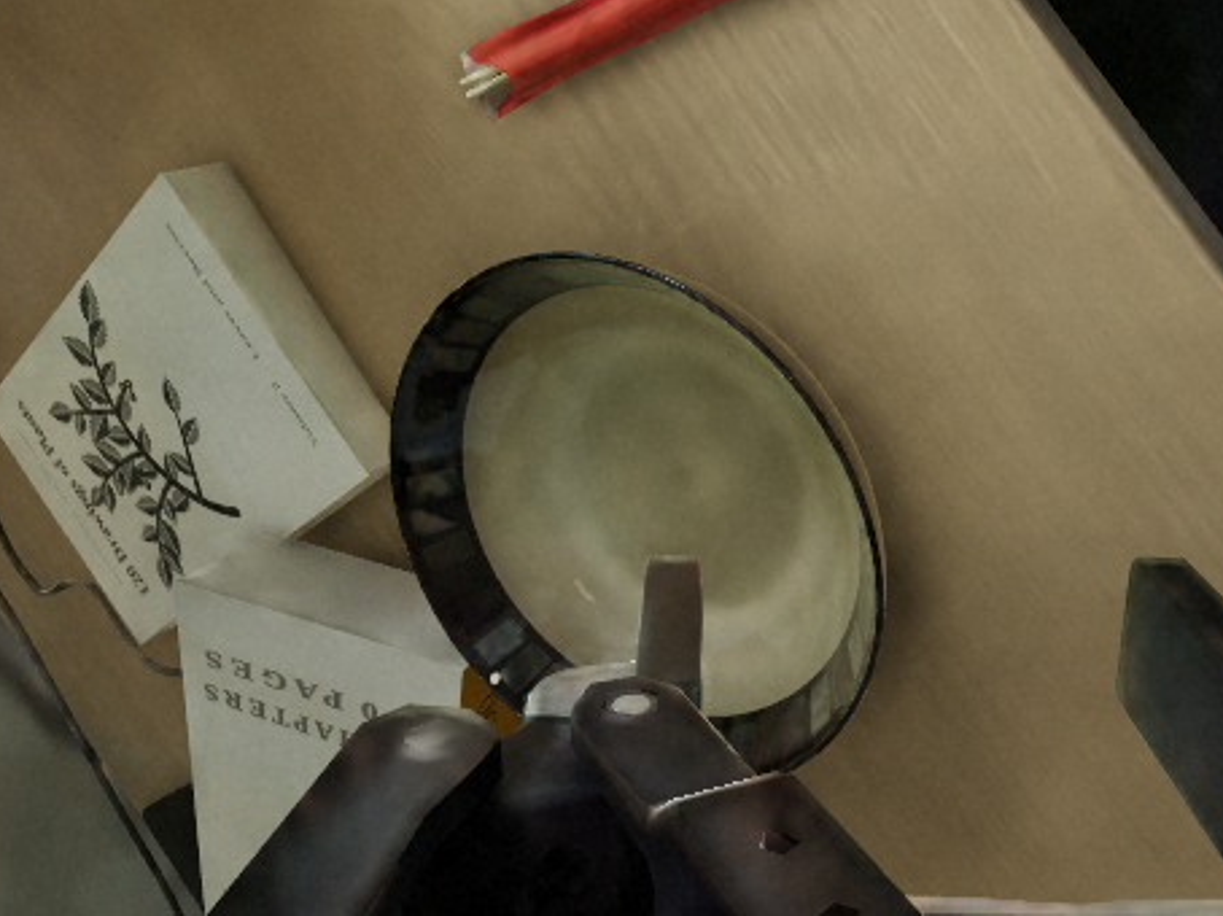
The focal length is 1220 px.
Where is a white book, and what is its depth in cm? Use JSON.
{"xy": [192, 367], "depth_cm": 55.2}
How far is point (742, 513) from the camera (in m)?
0.453
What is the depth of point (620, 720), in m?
0.116
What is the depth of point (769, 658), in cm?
45.1
